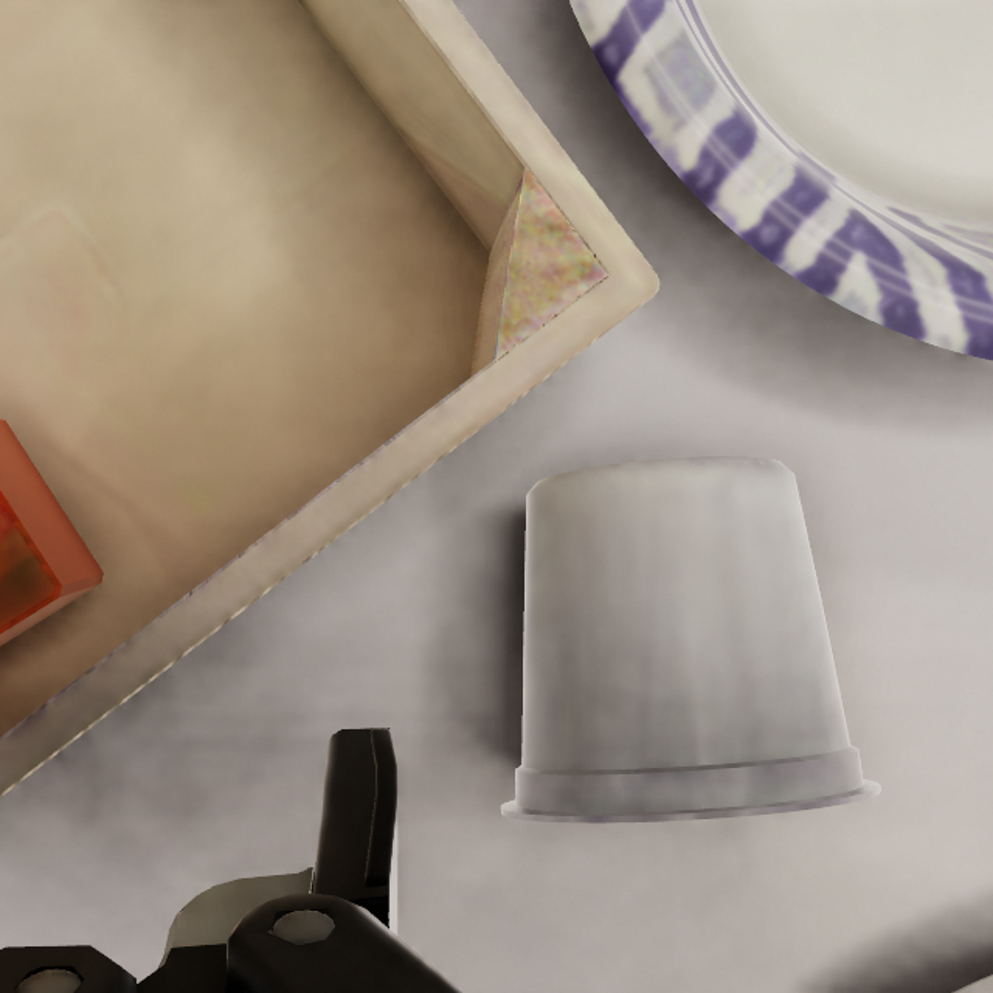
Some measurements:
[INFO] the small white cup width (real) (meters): 0.040
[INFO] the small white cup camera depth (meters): 0.178
